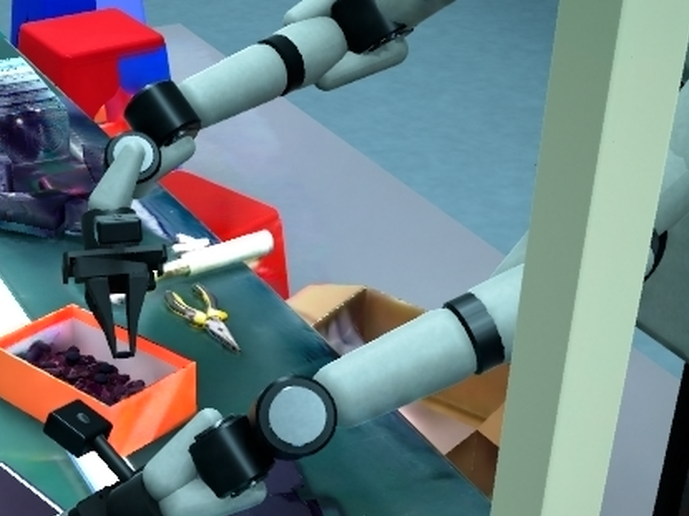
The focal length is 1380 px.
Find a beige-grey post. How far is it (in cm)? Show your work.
Pixel: (603, 206)
Opposite edges: (513, 347), (627, 366)
Apparent span = √((627 - 513)² + (366 - 347)²) = 116 px
Real span ≈ 4.8 cm
Depth = focal length × real span / apparent span = 1380 × 4.8 / 116 = 57.1 cm
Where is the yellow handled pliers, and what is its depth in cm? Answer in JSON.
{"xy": [211, 312], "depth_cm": 157.4}
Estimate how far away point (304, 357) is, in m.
1.515
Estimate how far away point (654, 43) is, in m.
0.507
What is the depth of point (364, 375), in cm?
107.1
